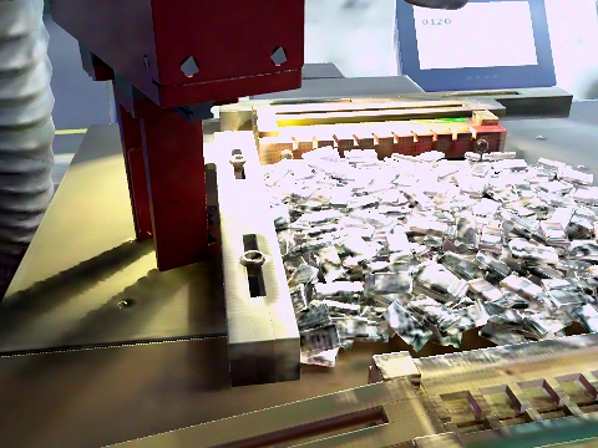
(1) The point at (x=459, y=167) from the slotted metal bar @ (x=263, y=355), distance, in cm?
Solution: 17.2 cm
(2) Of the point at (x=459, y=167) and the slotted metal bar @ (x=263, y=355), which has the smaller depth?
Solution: The slotted metal bar @ (x=263, y=355)
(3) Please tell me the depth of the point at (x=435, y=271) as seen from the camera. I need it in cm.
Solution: 21.7 cm
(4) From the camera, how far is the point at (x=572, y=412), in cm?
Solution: 16.5 cm
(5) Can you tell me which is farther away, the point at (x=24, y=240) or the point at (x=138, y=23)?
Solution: The point at (x=24, y=240)
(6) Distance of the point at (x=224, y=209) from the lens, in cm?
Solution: 26.7 cm
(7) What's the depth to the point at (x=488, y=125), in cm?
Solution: 36.7 cm
